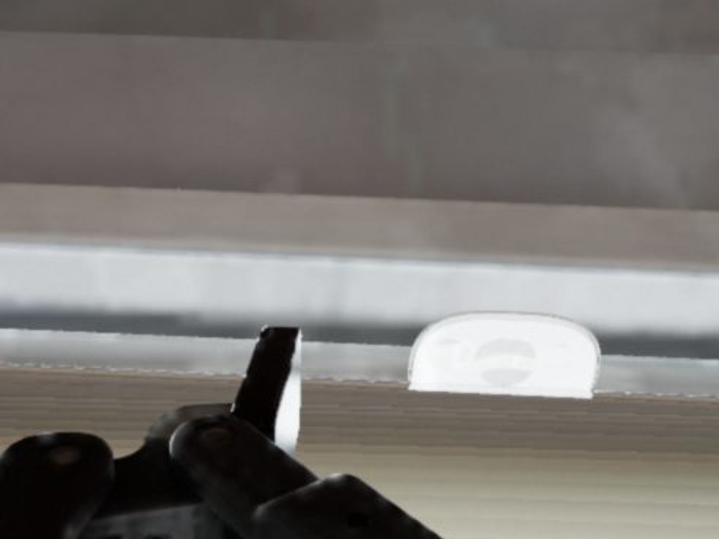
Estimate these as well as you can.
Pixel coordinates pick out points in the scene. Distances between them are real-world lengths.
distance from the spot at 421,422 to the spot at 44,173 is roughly 18.7 centimeters
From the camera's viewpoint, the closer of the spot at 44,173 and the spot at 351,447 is the spot at 351,447.
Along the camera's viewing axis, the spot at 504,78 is 37.2 centimeters out.
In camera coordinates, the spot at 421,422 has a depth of 24.2 centimeters.
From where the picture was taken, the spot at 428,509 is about 23.0 centimeters away.
